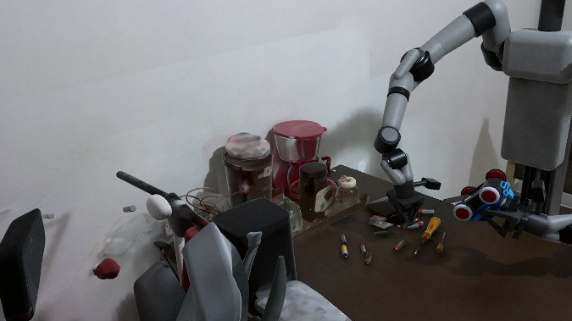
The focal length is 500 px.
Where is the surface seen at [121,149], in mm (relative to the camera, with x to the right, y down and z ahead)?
(-463, -31, 1386)

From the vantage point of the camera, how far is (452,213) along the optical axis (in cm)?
159.4

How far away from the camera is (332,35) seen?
182.5cm

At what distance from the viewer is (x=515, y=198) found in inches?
49.59

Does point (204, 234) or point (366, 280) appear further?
point (366, 280)

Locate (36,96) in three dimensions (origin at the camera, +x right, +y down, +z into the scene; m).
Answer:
(-0.611, -0.155, 1.200)

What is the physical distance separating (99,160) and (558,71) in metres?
1.285

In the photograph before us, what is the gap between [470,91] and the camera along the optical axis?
2.610 m

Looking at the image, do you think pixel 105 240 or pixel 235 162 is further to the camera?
pixel 235 162

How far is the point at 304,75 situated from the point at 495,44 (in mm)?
629

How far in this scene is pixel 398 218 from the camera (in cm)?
155.4

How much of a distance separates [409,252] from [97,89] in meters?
0.966

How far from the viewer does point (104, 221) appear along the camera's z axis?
4.623 feet

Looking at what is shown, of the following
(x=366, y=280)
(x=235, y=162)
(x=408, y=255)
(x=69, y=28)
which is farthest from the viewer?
(x=235, y=162)

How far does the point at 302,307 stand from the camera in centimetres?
118.1

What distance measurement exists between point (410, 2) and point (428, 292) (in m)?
1.301

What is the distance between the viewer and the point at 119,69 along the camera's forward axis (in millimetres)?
1323
